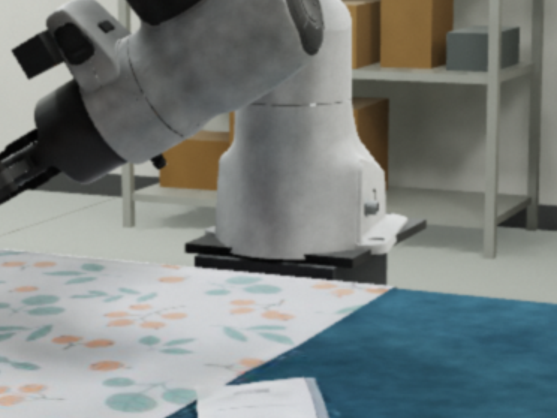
Pick the nearer of the spot at (298, 183) and the spot at (71, 141).
Out of the spot at (298, 183) and the spot at (71, 141), closest to the camera is the spot at (71, 141).

The spot at (292, 2) is how far from the spot at (57, 45)?
In the real scene, the spot at (57, 45) and the spot at (292, 2) are separated by 18cm, point to point.

The spot at (101, 17) — depth?
The distance between the lens and the spot at (101, 17) is 124cm.

How far is the spot at (71, 141) away from the spot at (101, 17)?
Straight-line distance, the spot at (71, 141) to the spot at (101, 17): 10cm.

Compute the depth of the spot at (288, 164) in camera coordinates.
The distance between the lens and the spot at (288, 164) is 151cm.

